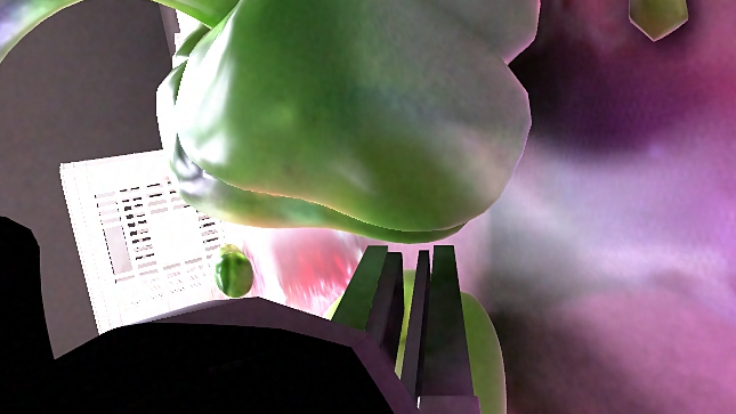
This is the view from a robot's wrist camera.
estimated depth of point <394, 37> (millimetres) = 66
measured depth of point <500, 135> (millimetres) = 78
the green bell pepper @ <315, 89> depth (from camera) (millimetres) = 67
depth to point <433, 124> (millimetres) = 71
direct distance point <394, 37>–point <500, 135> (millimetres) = 26
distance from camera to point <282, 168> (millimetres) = 77
